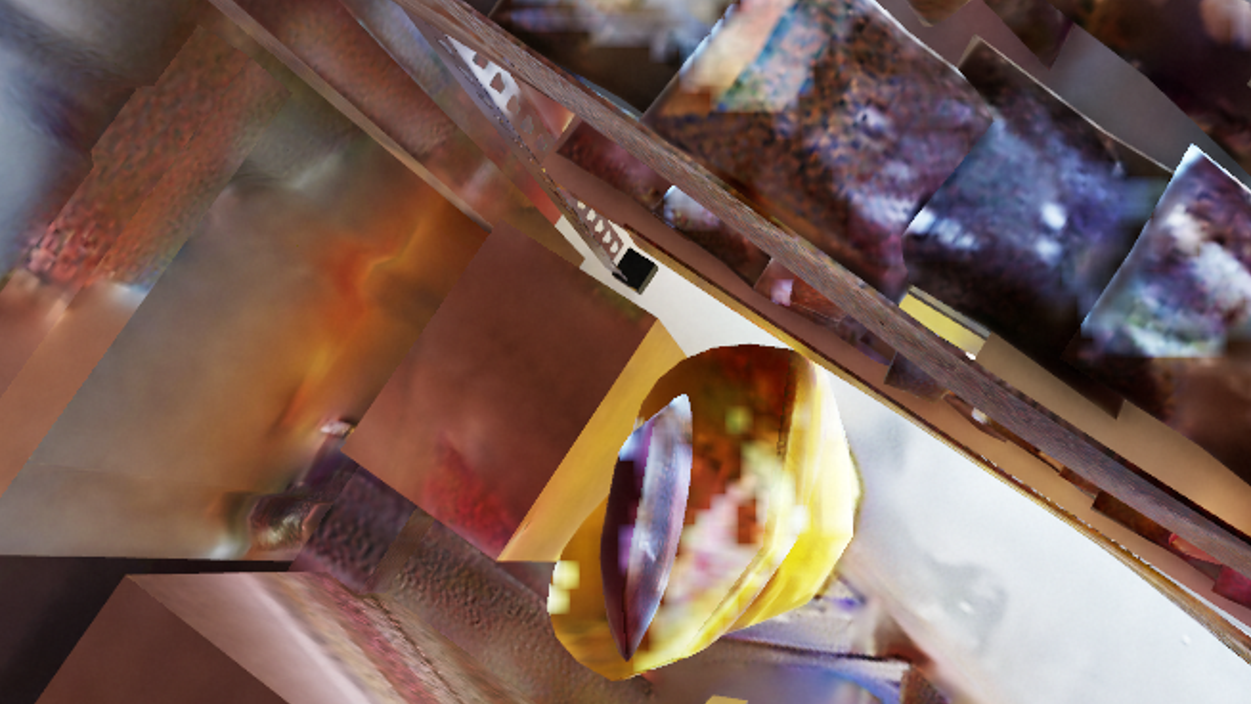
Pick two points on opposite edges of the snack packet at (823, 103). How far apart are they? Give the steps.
True span ≈ 12.0 cm
Edge pixels: (716, 23), (939, 189)
Span in pixels = sqrt((939 - 716)^2 + (189 - 23)^2) = 278 px
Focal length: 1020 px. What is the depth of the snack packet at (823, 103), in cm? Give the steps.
Depth = focal length * true span / span in pixels = 1020 * 12.0 / 278 = 44.0 cm
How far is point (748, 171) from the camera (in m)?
0.439
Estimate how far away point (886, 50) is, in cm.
43.4
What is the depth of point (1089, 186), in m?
0.439
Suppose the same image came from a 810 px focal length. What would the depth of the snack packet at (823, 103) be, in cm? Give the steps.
Depth = focal length * true span / span in pixels = 810 * 12.0 / 278 = 35.0 cm
